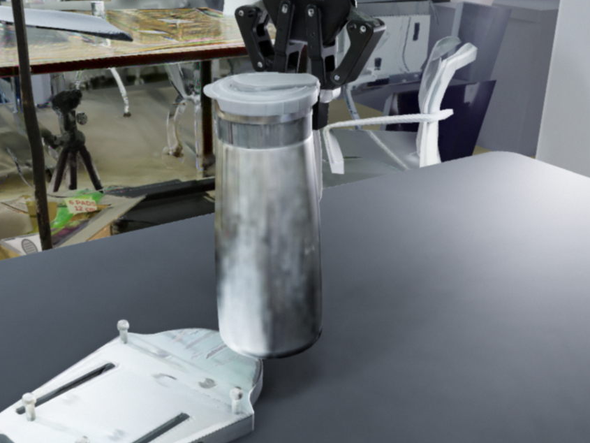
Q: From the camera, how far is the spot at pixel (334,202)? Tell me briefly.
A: 1150 millimeters or so.
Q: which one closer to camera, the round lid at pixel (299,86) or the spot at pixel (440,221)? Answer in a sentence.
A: The closer one is the round lid at pixel (299,86).
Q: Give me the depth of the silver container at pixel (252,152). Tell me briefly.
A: Estimated at 558 millimeters.
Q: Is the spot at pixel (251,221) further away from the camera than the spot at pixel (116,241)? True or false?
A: false
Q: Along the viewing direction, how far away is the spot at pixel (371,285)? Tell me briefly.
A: Somewhere near 898 millimeters.
